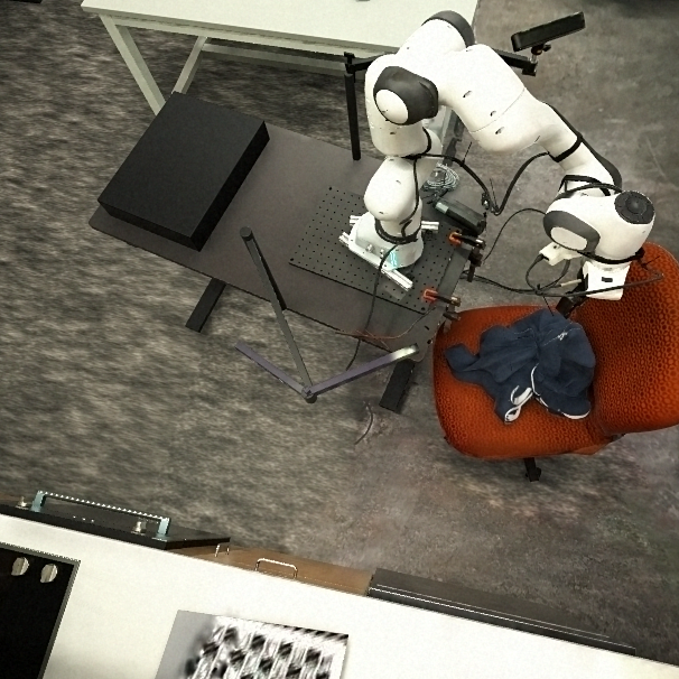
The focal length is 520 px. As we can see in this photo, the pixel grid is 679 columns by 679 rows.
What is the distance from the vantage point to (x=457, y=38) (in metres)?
0.909

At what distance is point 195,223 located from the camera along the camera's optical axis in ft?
5.263

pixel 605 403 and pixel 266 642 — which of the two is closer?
pixel 266 642

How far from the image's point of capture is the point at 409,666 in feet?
3.671

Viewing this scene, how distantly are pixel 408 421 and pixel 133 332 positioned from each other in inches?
52.35

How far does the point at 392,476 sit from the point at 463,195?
3.670 feet

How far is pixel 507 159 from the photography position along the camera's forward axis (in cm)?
257.4

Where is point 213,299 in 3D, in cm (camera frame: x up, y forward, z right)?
(18.0, 237.8, -57.4)

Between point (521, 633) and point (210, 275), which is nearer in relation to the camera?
point (521, 633)

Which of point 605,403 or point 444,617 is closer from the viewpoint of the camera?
point 444,617

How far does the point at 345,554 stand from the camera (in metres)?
2.021

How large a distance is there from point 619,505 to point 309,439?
1228mm

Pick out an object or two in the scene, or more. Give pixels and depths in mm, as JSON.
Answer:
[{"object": "blue hooded sweatshirt", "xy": [515, 364], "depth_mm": 1605}]

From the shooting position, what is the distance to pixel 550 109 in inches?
36.54

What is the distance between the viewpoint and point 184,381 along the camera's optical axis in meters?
2.331

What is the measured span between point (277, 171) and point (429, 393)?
1.085m

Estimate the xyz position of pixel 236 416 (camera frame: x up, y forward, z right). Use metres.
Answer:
(-0.332, 2.253, -0.443)

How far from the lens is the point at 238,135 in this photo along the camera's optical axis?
1.710 metres
